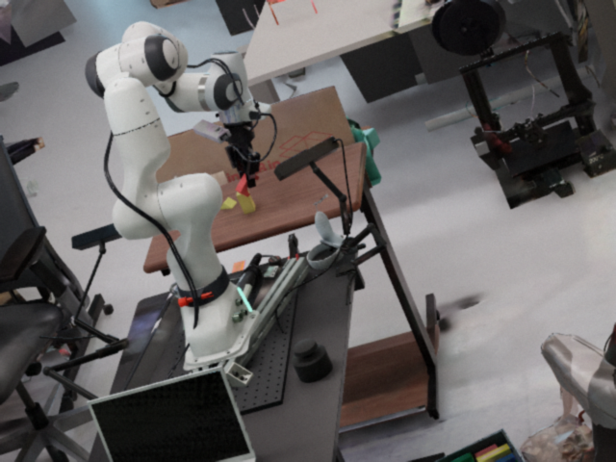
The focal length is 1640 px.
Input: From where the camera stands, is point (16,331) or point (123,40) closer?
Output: Point (123,40).
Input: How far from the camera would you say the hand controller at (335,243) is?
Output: 3.99 meters.
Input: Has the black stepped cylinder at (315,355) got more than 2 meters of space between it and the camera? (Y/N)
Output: Y.
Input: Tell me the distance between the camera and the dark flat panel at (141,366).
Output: 3.88 meters.
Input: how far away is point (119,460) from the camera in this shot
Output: 3.44 meters.
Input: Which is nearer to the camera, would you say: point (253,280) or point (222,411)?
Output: Point (222,411).
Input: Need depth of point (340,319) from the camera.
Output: 3.75 meters.
